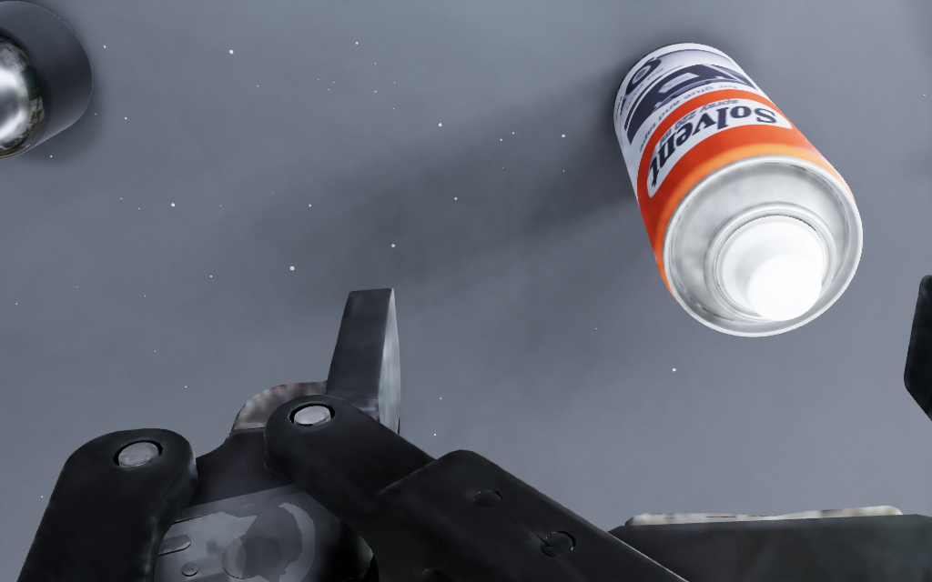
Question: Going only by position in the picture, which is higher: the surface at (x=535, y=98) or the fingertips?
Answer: The surface at (x=535, y=98).

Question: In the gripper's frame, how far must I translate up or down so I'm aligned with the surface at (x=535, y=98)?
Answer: Down 1.5 centimetres.

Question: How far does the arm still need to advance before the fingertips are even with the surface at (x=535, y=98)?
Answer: Approx. 21.8 centimetres.

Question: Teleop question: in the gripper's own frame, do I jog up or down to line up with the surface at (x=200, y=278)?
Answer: Down.

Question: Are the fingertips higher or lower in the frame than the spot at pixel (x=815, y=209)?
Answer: Lower.

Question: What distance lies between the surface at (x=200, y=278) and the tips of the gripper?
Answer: Approx. 28.7 centimetres.

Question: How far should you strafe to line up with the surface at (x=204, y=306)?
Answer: Left 14.2 centimetres.

